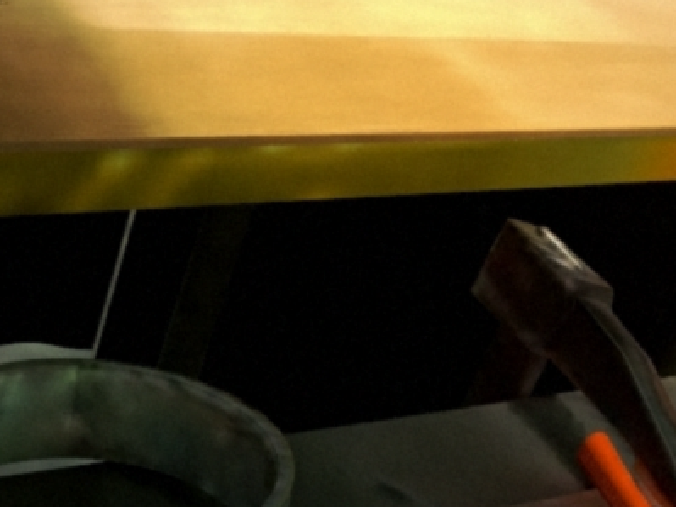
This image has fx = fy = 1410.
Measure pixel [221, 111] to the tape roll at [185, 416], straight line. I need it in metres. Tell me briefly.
Approximately 0.156 m.
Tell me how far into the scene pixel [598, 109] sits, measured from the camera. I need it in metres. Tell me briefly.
Maybe 0.556 m.
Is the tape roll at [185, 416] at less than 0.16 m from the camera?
no
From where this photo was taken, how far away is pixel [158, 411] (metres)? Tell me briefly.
0.332 m from the camera.
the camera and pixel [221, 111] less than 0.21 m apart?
no
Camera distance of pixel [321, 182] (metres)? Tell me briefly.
Pixel [321, 182] sits about 0.483 m away.
